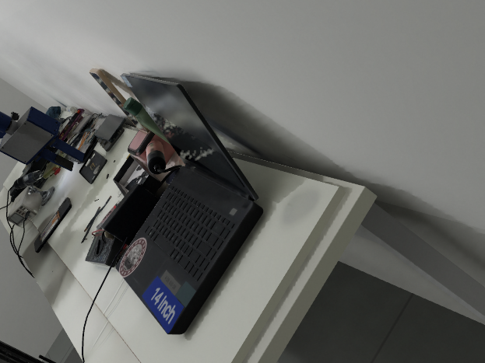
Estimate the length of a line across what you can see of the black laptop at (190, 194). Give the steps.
Actual span ≈ 33.5 cm
Edges: (188, 327), (192, 100)
Span in pixels = √((192 − 188)² + (327 − 100)²) = 227 px
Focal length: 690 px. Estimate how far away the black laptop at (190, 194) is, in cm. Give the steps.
Depth = focal length × actual span / span in pixels = 690 × 33.5 / 227 = 101.8 cm
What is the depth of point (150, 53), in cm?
101.3
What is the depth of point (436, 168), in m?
0.74
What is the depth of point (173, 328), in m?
1.02
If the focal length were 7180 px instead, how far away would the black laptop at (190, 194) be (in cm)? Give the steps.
Depth = focal length × actual span / span in pixels = 7180 × 33.5 / 227 = 1059.6 cm
